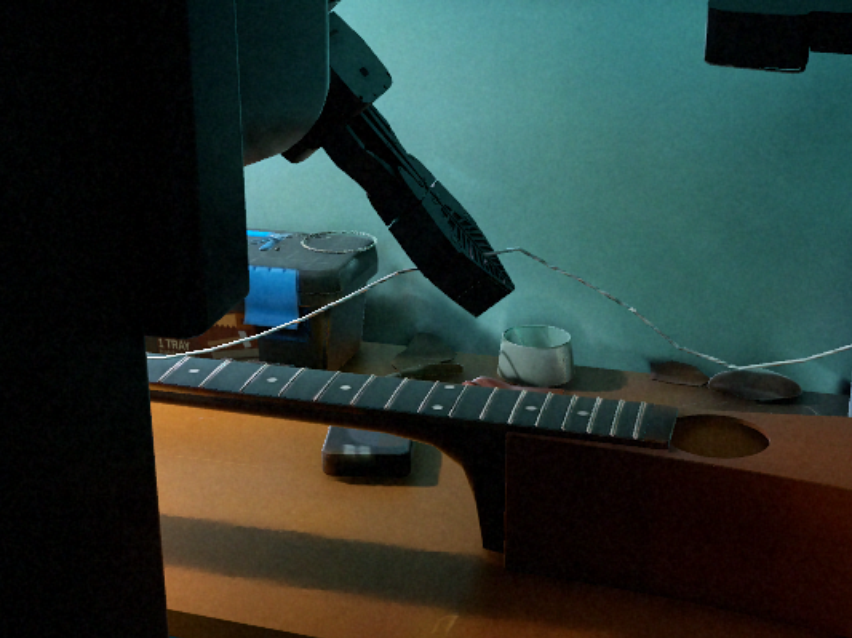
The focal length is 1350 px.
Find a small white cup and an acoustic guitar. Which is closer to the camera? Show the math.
Small white cup: at (526, 352), depth ≈ 106.5 cm
Acoustic guitar: at (673, 490), depth ≈ 74.9 cm
Comparison: 74.9 < 106.5
Answer: acoustic guitar
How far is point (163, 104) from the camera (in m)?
0.450
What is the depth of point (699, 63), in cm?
101.8
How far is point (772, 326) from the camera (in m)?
1.066
